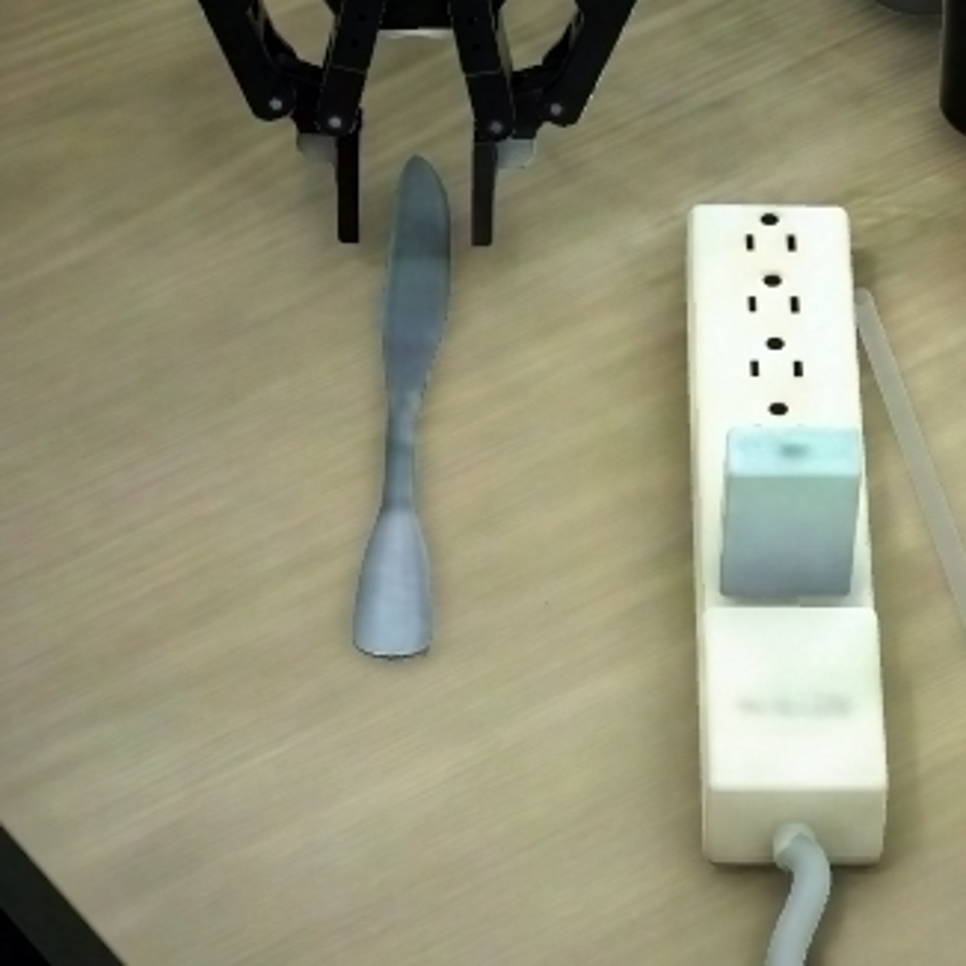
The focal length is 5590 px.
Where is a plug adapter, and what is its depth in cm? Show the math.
Position in the image: (810, 534)
Edges: (720, 508), (858, 513)
Apparent size = √((858 − 720)² + (513 − 508)²) = 138 px
Actual size ≈ 3.9 cm
Distance from the camera = focal length × actual size / apparent size = 5590 × 3.9 / 138 = 158.0 cm
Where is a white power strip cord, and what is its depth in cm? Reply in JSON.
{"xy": [804, 905], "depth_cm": 150.1}
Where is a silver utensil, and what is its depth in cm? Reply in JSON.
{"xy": [425, 282], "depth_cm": 170.8}
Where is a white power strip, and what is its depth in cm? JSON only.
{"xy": [795, 274], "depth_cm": 168.1}
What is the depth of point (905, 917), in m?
1.523
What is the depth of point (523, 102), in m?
1.682
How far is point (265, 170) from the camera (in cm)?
175.0
